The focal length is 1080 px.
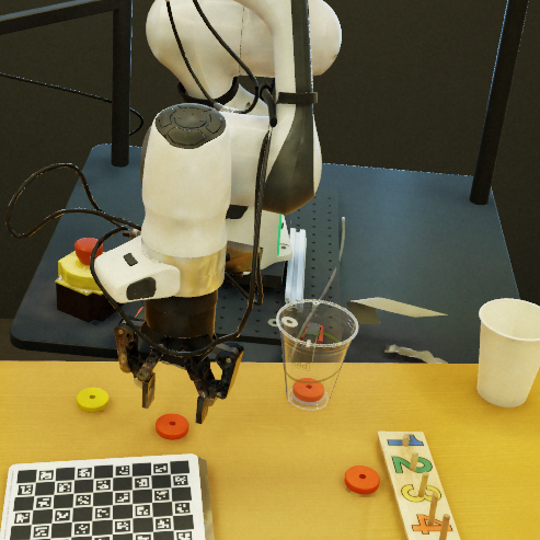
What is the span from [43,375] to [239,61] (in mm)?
441

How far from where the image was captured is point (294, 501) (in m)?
1.15

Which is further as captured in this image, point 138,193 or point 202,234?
point 138,193

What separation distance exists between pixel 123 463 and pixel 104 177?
0.81 m

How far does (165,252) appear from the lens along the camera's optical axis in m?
1.06

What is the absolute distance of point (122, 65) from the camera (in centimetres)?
179.5

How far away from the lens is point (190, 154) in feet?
3.31

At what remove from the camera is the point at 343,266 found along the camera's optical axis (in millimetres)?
1669

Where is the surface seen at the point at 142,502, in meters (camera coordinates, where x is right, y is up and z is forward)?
(-0.129, -0.236, 1.102)

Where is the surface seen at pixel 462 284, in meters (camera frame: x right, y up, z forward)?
(0.291, -0.021, 1.653)

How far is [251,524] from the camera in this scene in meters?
1.11

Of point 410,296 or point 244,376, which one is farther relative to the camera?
point 410,296

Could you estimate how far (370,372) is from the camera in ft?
4.45

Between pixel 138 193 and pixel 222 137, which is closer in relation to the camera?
pixel 222 137

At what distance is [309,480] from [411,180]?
0.88 m

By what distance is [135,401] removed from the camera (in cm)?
126.7

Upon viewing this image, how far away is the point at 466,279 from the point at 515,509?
1.813 ft
